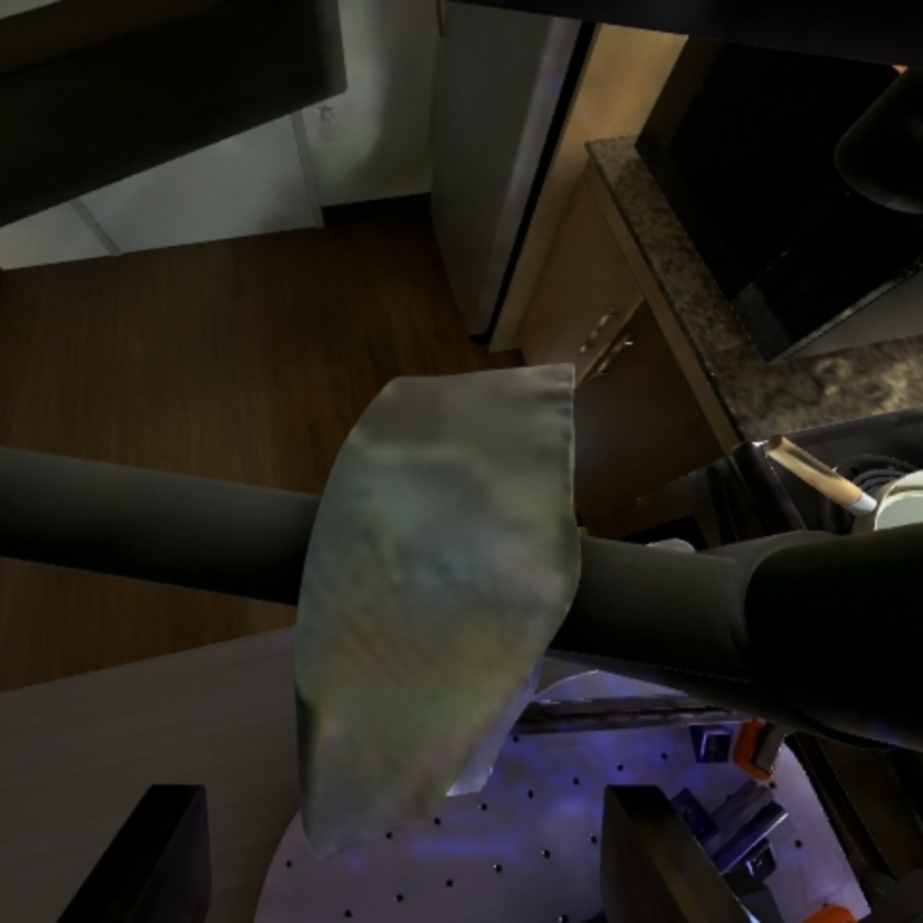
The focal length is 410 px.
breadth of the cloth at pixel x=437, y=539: 1.5 in
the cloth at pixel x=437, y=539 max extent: 2.9 in
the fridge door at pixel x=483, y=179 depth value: 48.2 in
